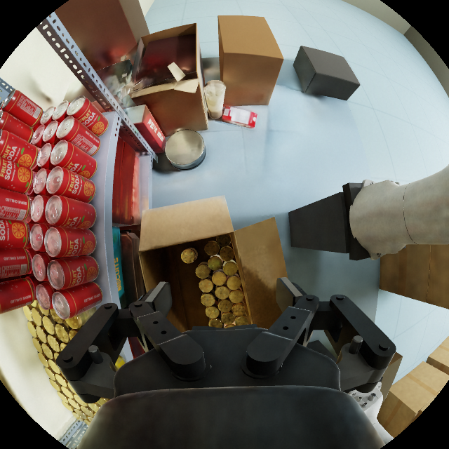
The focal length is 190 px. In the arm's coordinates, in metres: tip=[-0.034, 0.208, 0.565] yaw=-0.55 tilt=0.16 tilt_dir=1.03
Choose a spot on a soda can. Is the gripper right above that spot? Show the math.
Soda can: at (67, 302)
Going straight down, the gripper lands at: (222, 249)
Error right in the image ≈ -0.277 m
Error up in the image ≈ -0.065 m
Image right, in the arm's axes = (cos(yaw), sin(yaw)) = (cos(-0.55), sin(-0.55)) = (0.853, -0.523)
Image up, in the arm's axes = (-sin(yaw), cos(yaw)) = (0.523, 0.853)
Move = error right · image right + error up · image up = -0.277 · (0.853, -0.523) + (-0.065) · (0.523, 0.853) = (-0.270, 0.089) m
Goal = tip + move = (-0.034, 0.208) + (-0.270, 0.089) = (-0.304, 0.297) m
Length of the move = √((-0.270)² + 0.089²) = 0.284 m
Lined up (within 0.02 m)? 0.284 ≥ 0.02, so no
